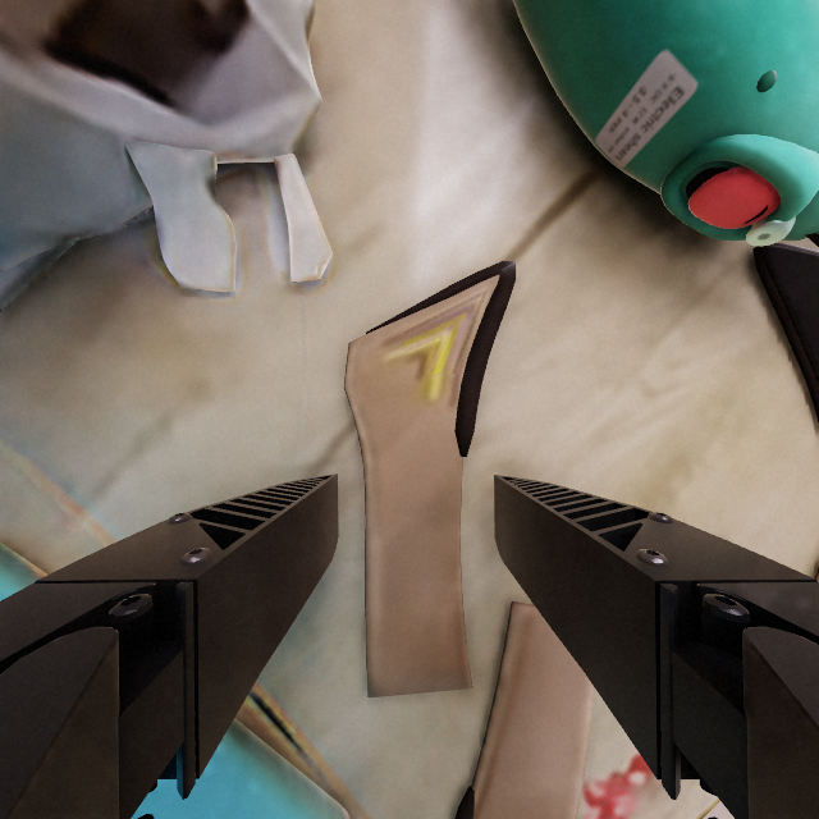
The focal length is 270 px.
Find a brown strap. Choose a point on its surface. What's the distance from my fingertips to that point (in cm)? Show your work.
Where the fingertips would meet: at (416, 508), depth ≈ 10.3 cm
Brown strap: at (421, 608), depth ≈ 10.8 cm
Ahead = object depth - fingertip depth = 10.8 - 10.3 = 0.5 cm
Right of the fingertips ≈ 0.2 cm
Down from the fingertips ≈ 4.2 cm
Straight-line distance = sqrt(ahead^2 + right^2 + down^2) = sqrt(0.5^2 + 0.2^2 + 4.2^2) = 4.2 cm
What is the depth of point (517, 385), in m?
0.11
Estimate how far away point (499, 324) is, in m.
0.11
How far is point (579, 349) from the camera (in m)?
0.11
